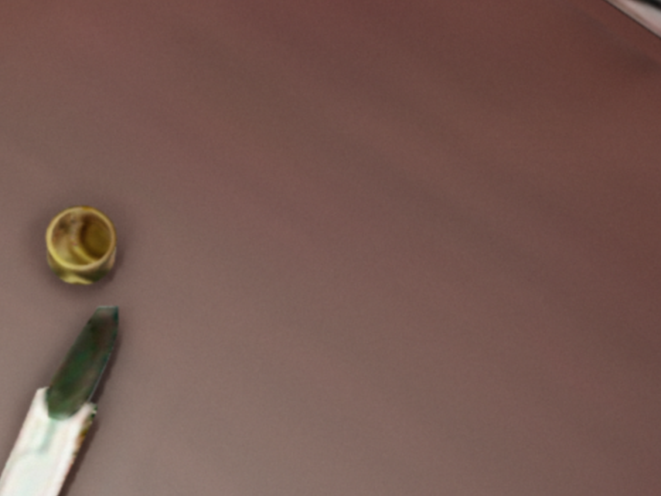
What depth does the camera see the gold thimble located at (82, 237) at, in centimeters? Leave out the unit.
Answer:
115.8
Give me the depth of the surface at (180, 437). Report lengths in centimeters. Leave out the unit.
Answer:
113.6
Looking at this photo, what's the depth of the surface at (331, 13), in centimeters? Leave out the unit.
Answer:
119.8
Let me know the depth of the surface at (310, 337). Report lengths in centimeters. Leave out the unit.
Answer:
115.2
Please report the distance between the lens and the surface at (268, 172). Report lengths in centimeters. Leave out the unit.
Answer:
117.4
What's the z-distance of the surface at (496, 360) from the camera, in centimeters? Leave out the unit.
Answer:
115.4
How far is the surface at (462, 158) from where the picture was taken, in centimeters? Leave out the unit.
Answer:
118.1
